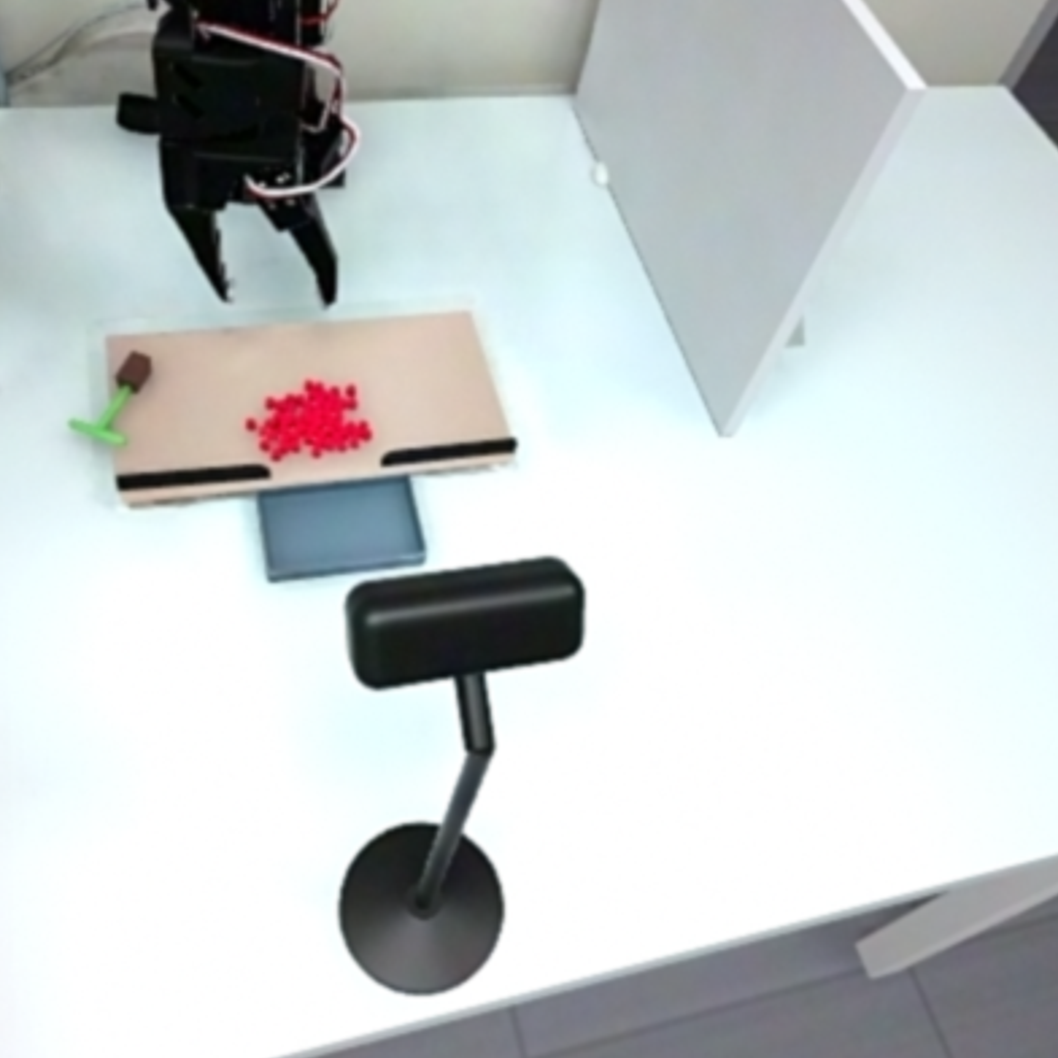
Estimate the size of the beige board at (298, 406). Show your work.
Physical size ≈ 21.2 cm
Endpoints: (113, 420), (496, 392)
Apparent size = √((496 - 113)² + (420 - 392)²) = 384 px
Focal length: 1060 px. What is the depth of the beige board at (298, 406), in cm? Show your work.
Distance = focal length · physical size / apparent size = 1060 · 21.2 / 384 = 58.5 cm
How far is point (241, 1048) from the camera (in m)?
0.421
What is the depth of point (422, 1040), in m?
1.096
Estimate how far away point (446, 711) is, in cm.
51.8
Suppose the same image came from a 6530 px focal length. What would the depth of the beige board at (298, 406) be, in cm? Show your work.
Distance = focal length · physical size / apparent size = 6530 · 21.2 / 384 = 360.5 cm
